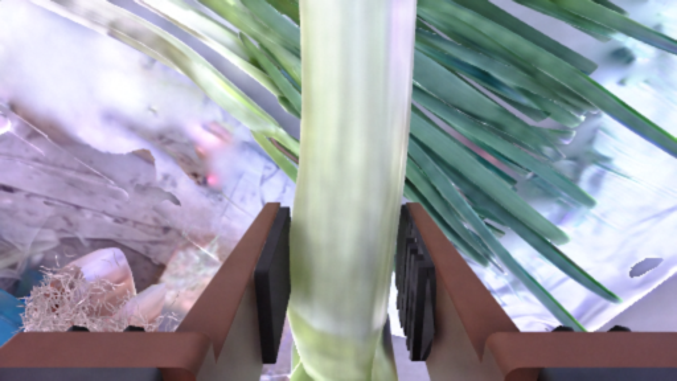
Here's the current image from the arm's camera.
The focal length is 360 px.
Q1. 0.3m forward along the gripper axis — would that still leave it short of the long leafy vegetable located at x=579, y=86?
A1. no

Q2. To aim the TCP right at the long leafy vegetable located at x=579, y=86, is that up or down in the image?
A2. up

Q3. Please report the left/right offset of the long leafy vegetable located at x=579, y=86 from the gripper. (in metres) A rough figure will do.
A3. 0.20 to the right

